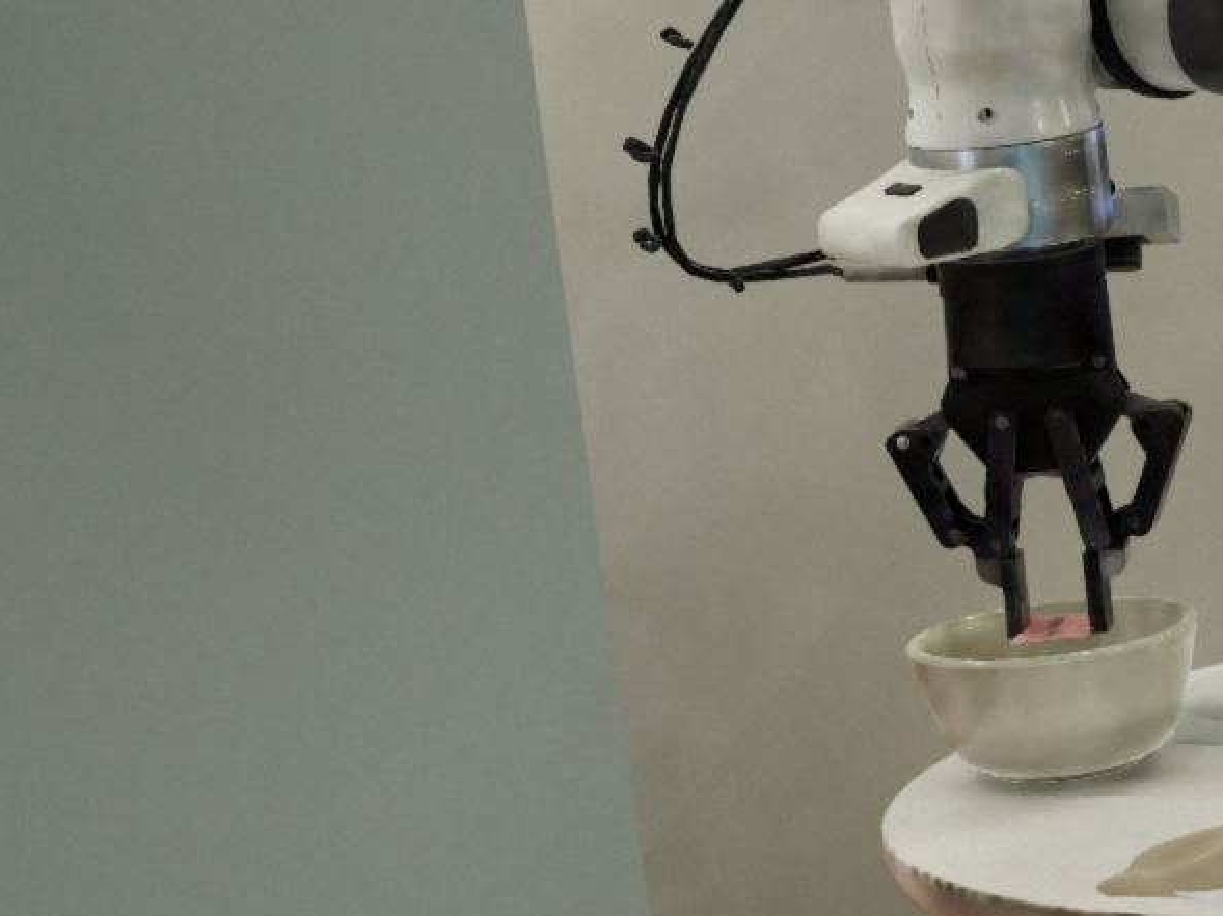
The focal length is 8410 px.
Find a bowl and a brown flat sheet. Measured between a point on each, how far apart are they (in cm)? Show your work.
Bowl: at (1103, 715), depth ≈ 372.8 cm
Brown flat sheet: at (1180, 867), depth ≈ 353.4 cm
Gap across the image ≈ 6.8 cm
Depth gap = 372.8 - 353.4 = 19.4 cm
Distance = √(gap across the image² + depth gap²) = √(6.8² + 19.4²) = 20.6 cm
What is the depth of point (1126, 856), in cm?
359.4
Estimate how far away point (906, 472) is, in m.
3.767
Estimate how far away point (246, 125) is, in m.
2.404
